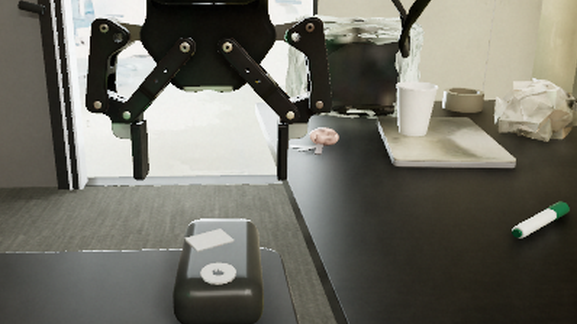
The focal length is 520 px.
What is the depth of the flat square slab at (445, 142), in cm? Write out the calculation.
Physical span ≈ 22.7 cm
Opposite edges: (384, 142), (497, 142)
Span in the image = 497 − 384 = 113 px
Distance = focal length × physical span / span in the image = 520 × 22.7 / 113 = 104.5 cm
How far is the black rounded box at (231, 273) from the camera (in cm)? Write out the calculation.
Physical span ≈ 5.4 cm
Opposite edges: (176, 273), (262, 273)
Span in the image = 262 − 176 = 86 px
Distance = focal length × physical span / span in the image = 520 × 5.4 / 86 = 32.7 cm
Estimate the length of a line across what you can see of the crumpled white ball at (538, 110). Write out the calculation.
Physical span ≈ 13.2 cm
Opposite edges: (533, 138), (545, 81)
Span in the image = √((545 − 533)² + (138 − 81)²) = 58 px
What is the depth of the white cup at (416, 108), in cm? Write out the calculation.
Physical span ≈ 6.7 cm
Opposite edges: (397, 108), (431, 108)
Span in the image = 431 − 397 = 34 px
Distance = focal length × physical span / span in the image = 520 × 6.7 / 34 = 102.5 cm
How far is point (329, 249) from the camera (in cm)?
66.0
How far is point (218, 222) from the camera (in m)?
0.387
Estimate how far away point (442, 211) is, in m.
0.768
